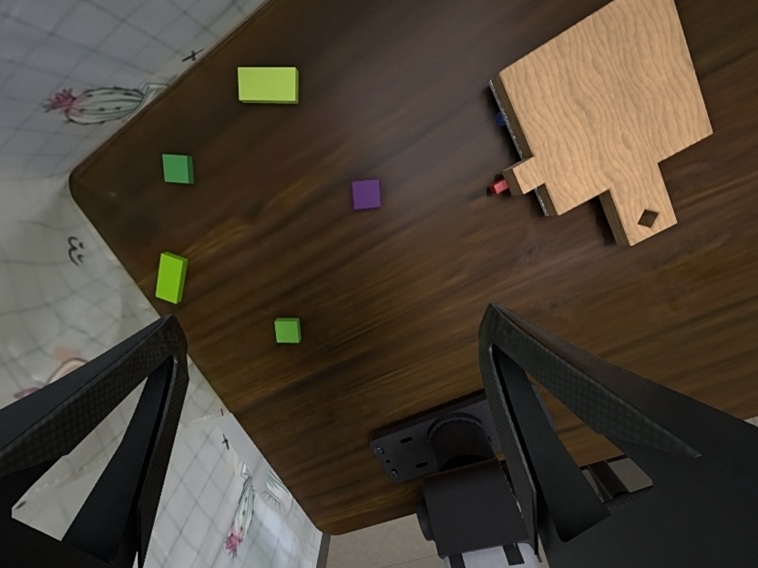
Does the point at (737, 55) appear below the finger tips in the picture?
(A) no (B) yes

(A)

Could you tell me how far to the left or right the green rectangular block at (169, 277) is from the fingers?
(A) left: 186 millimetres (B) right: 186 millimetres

(A)

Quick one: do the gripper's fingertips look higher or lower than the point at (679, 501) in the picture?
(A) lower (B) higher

(B)

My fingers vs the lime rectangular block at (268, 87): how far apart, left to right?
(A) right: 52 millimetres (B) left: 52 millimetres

(B)

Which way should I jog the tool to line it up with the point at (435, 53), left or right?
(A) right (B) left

(A)

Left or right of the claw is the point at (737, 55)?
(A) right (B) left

(A)

